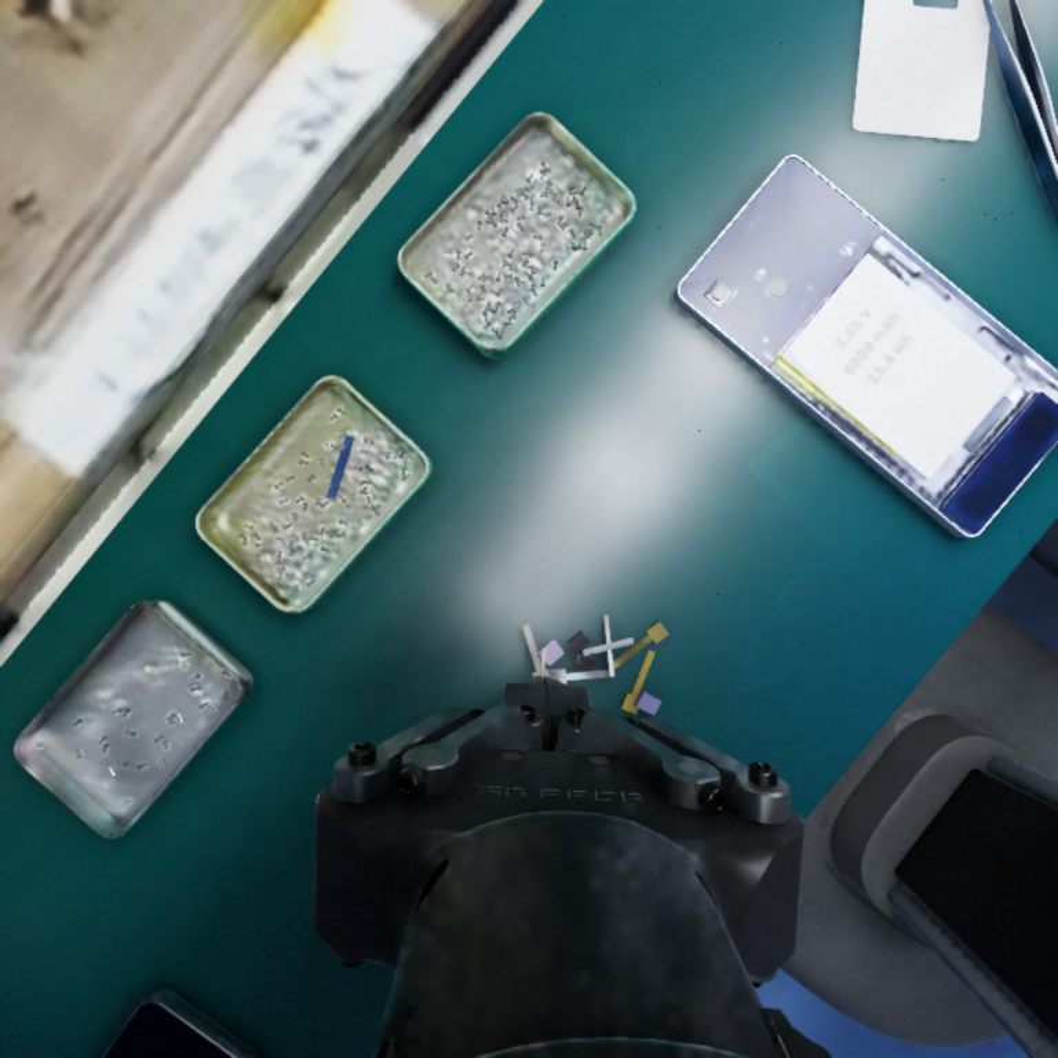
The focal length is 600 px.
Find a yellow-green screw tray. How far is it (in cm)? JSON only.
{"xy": [265, 539], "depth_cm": 26.2}
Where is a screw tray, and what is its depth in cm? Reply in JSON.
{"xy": [526, 193], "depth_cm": 26.0}
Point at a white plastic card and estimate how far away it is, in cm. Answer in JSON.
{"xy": [927, 48], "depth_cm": 26.0}
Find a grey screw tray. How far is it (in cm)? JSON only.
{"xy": [105, 770], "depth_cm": 26.2}
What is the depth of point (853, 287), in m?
0.25
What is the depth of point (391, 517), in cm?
25.2
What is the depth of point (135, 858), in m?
0.27
